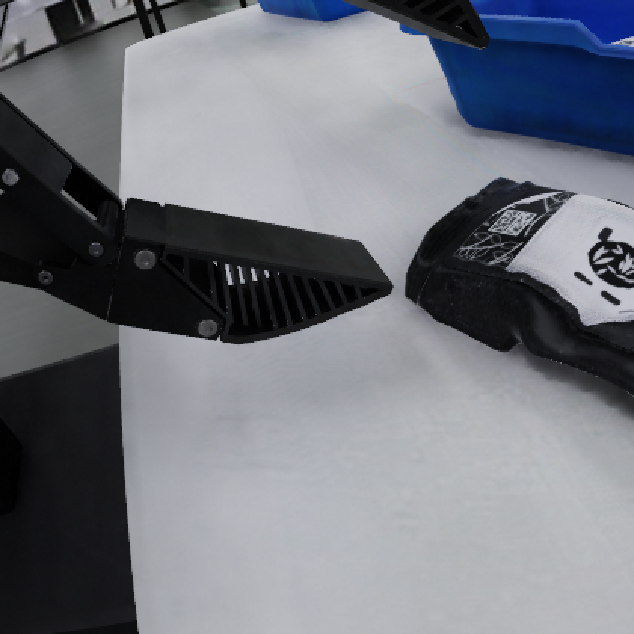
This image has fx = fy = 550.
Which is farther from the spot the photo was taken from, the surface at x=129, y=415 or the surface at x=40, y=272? surface at x=129, y=415
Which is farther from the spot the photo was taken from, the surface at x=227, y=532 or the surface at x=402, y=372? surface at x=402, y=372
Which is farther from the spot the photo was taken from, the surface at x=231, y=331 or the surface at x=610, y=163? surface at x=610, y=163
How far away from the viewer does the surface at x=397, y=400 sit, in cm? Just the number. 18.2
